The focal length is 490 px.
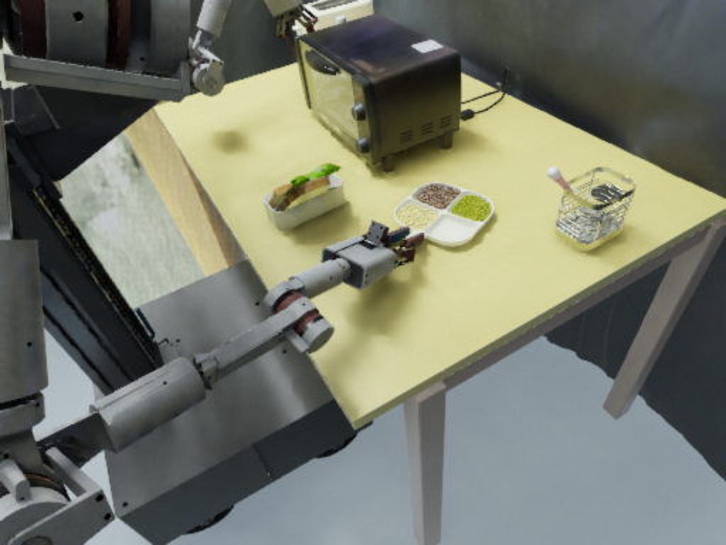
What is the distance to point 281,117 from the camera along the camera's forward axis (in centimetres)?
132.4

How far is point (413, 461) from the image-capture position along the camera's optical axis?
88.9cm

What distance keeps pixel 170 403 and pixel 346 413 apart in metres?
0.27

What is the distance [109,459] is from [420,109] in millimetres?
985

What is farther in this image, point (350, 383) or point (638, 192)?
point (638, 192)

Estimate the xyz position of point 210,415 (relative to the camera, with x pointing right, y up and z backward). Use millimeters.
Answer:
(-338, -316, -1077)

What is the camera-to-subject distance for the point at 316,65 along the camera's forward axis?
40.90 inches

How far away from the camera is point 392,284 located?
83.6 centimetres

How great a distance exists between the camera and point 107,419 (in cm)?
44.4

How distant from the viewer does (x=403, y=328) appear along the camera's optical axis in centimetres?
76.6

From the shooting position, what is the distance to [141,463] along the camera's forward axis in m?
1.01

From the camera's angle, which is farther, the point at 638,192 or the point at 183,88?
the point at 638,192

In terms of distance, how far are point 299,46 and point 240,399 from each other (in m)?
0.85

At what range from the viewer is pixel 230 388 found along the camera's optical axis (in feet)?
3.68

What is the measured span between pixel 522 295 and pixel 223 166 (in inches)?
30.12

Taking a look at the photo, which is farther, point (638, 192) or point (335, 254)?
point (638, 192)

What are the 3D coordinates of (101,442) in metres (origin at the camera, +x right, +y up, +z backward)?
(-0.244, -0.158, -0.452)
